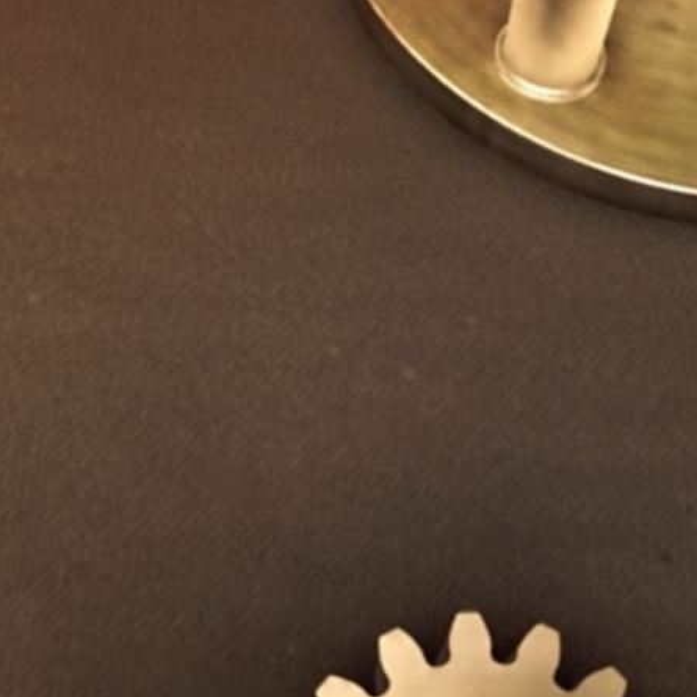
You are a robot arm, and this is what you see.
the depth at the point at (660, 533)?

0.132 meters

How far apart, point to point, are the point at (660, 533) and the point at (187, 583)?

0.064 meters

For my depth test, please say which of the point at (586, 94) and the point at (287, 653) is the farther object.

the point at (586, 94)

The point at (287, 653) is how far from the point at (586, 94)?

0.096 meters

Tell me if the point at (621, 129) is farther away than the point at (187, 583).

yep

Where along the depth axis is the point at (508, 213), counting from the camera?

0.156 meters

